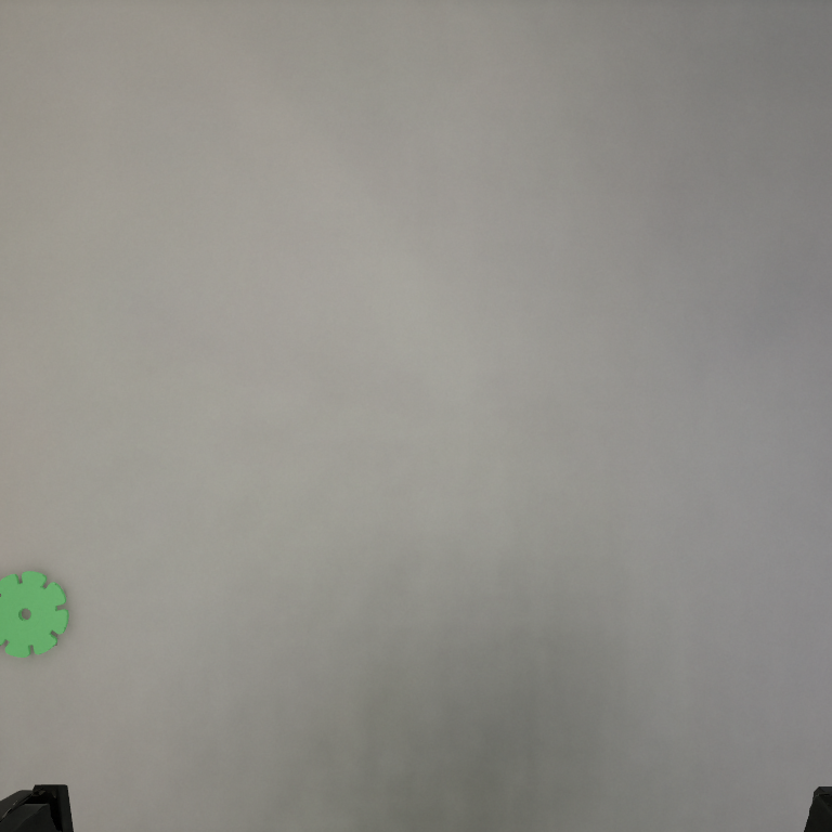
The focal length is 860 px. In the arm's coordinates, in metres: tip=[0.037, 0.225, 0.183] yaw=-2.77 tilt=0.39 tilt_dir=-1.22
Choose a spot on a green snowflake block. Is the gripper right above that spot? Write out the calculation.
Green snowflake block: at (52, 621)
Where the gripper would land: (432, 568)
Error right in the image ≈ -0.149 m
Error up in the image ≈ -0.019 m
Image right, in the arm's axes = (cos(yaw), sin(yaw)) = (cos(-2.77), sin(-2.77)) = (-0.932, -0.363)
Image up, in the arm's axes = (-sin(yaw), cos(yaw)) = (0.363, -0.932)
Move = error right × image right + error up × image up = -0.149 × (-0.932, -0.363) + (-0.019) × (0.363, -0.932) = (0.132, 0.072) m
Goal = tip + move = (0.037, 0.225) + (0.132, 0.072) = (0.169, 0.297) m
Distance to move = √(0.132² + 0.072²) = 0.150 m
Lined up (within 0.02 m)? 0.150 ≥ 0.02, so no
